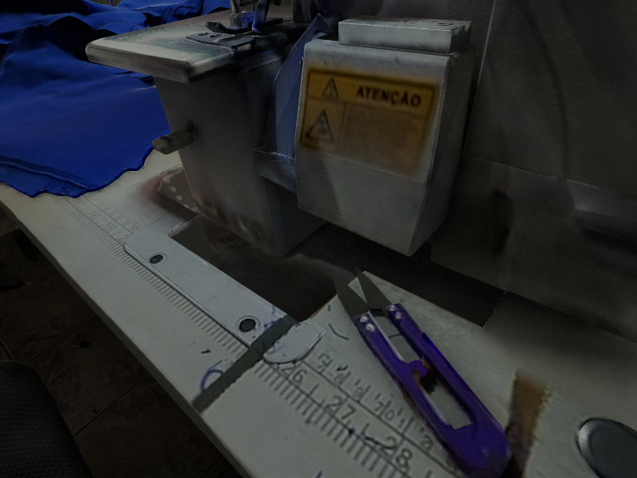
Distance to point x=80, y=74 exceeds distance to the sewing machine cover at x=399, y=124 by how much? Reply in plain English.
Seen from the camera, point x=80, y=74 lies further off than the sewing machine cover at x=399, y=124 by about 33.7 centimetres.
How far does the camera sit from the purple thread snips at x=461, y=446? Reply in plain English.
From the viewpoint of this photo, the purple thread snips at x=461, y=446 are 12.3 centimetres away.
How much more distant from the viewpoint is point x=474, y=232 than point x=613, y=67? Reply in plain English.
Taking point x=613, y=67 as the reference, point x=474, y=232 is farther away by 5.9 centimetres.
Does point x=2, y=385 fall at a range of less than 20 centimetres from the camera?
no
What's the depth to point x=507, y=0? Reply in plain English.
The camera depth at point x=507, y=0 is 13.1 centimetres.
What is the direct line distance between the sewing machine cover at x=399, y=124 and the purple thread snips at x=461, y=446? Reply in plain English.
A straight line from the sewing machine cover at x=399, y=124 to the purple thread snips at x=461, y=446 would be 12.1 centimetres long.
